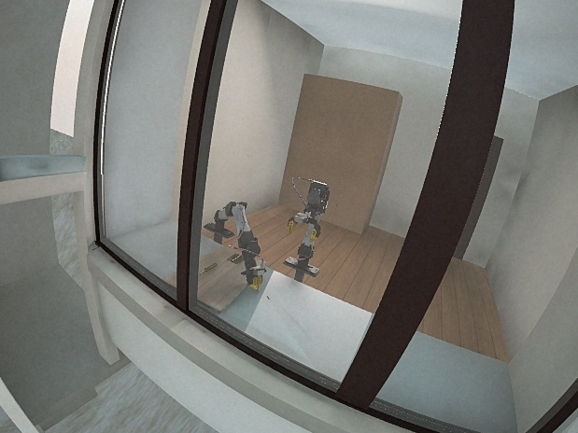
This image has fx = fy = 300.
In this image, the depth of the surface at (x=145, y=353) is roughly 139.8cm.
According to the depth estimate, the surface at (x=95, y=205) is 134.8cm from the camera.
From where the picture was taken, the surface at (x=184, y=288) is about 109.3cm away.
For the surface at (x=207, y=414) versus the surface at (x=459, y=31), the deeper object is the surface at (x=207, y=414).
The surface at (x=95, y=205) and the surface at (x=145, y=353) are 85.5cm apart.
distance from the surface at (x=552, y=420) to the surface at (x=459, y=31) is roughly 117.5cm
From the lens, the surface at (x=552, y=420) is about 51.4cm away.
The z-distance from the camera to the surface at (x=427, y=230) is 62.6cm.
